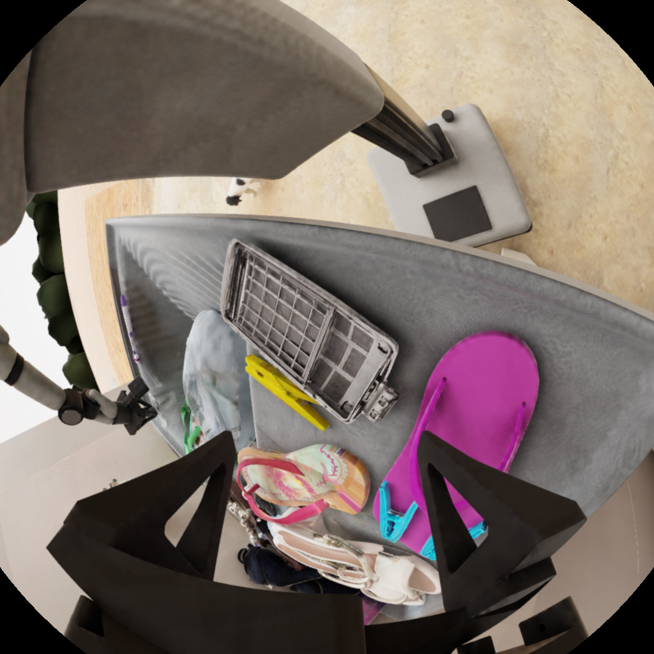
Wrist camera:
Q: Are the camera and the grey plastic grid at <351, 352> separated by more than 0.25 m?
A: no
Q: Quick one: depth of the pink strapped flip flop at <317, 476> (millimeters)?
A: 255 mm
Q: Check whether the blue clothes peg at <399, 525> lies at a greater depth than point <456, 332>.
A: yes
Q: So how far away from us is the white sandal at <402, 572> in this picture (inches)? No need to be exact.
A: 8 in
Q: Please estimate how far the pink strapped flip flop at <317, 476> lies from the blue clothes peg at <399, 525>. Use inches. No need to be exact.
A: 4 in
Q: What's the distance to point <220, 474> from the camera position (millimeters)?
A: 98 mm
